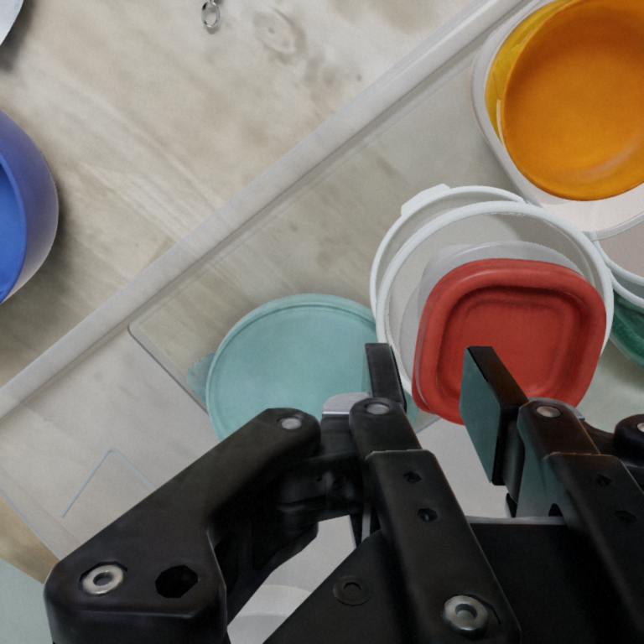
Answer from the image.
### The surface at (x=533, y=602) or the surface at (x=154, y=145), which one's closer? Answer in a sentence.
The surface at (x=533, y=602) is in front.

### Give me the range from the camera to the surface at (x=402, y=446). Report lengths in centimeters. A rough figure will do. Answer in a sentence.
That's 11 centimeters.

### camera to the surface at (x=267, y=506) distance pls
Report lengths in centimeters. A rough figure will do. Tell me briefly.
Looks like 12 centimeters.

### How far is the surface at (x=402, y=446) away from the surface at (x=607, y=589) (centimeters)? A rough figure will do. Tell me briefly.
roughly 4 centimeters

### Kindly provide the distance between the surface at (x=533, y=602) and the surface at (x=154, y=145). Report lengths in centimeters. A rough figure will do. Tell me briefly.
About 26 centimeters, straight-line.

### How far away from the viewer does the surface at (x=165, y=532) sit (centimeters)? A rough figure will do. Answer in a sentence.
Its depth is about 9 centimeters.

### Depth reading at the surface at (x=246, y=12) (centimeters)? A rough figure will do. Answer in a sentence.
I'd estimate 26 centimeters.

